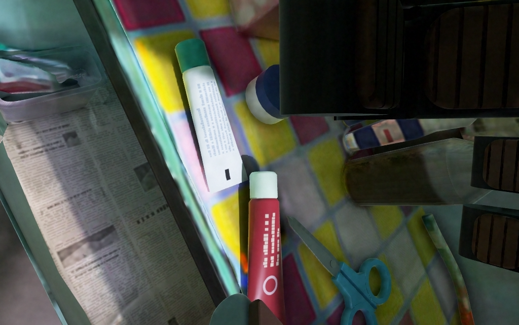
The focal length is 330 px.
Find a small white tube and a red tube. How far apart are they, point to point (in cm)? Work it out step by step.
Small white tube: at (229, 167), depth ≈ 18.6 cm
Red tube: at (268, 258), depth ≈ 17.9 cm
Gap across the image ≈ 5.4 cm
Depth gap = 18.6 - 17.9 = 0.7 cm
Distance = sqrt(gap across the image^2 + depth gap^2) = sqrt(5.4^2 + 0.7^2) = 5.4 cm
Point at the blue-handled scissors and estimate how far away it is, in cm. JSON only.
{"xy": [363, 294], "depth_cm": 22.6}
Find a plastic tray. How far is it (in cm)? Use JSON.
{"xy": [45, 88], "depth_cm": 39.2}
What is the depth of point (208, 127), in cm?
17.8
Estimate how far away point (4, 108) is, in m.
0.388
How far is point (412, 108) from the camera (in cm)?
6.4
